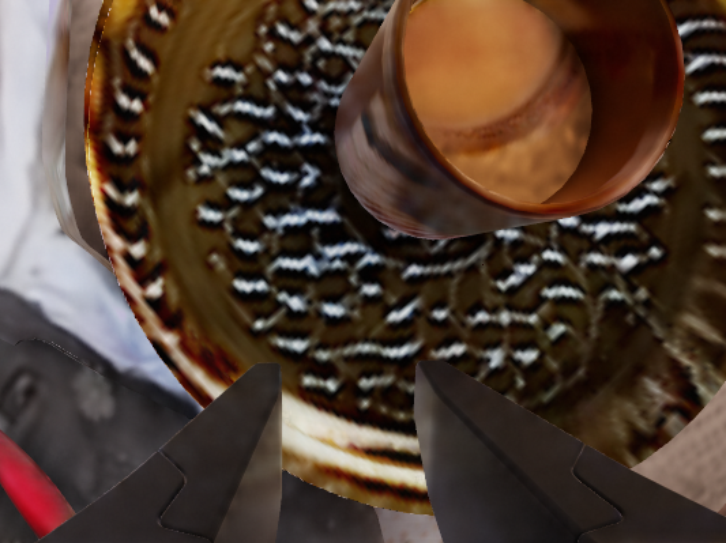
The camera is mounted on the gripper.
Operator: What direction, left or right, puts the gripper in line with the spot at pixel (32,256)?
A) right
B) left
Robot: B)
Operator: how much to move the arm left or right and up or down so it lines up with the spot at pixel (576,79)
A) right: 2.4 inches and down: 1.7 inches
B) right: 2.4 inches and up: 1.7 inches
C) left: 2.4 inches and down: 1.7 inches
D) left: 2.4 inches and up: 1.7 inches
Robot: B)
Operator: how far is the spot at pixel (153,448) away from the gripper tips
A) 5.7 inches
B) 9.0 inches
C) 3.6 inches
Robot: C)
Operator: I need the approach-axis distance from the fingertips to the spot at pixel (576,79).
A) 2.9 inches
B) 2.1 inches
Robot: A)
